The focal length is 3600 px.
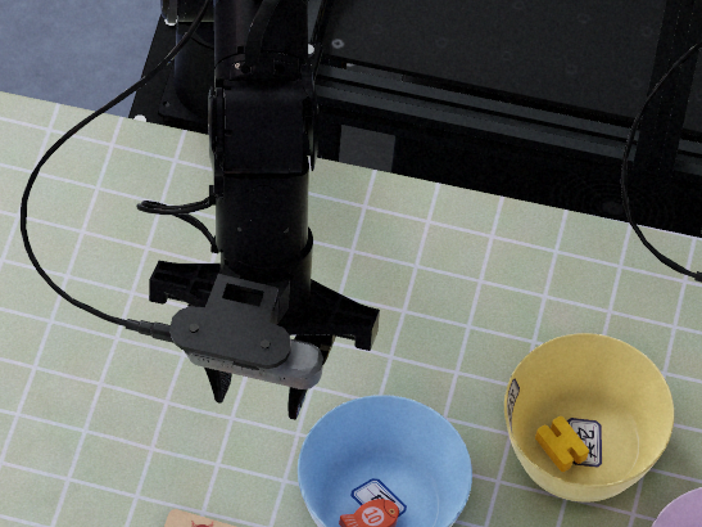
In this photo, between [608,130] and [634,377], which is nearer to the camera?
[634,377]

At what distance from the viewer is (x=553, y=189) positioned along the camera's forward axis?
299.4 cm

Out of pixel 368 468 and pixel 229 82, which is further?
pixel 368 468

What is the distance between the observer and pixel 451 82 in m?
2.706

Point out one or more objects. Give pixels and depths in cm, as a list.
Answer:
- blue bowl (342, 460): 245.9 cm
- yellow bowl (617, 375): 248.9 cm

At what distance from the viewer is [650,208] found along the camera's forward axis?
2987 mm

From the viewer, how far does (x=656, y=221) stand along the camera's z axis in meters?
3.000

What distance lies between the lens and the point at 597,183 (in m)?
2.974

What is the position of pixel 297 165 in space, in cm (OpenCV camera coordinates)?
(-3.2, -5.9, 216.1)

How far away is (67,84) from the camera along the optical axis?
356.0cm

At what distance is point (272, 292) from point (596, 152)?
1.802 feet

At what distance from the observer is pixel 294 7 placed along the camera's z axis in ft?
7.151

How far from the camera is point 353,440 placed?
2459 mm

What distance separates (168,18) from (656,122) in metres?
0.369

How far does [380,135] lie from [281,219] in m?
1.052

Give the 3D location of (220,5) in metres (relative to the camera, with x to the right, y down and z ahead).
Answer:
(-0.079, -0.156, 2.185)

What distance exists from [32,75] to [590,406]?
1.206m

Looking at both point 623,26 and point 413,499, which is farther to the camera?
point 623,26
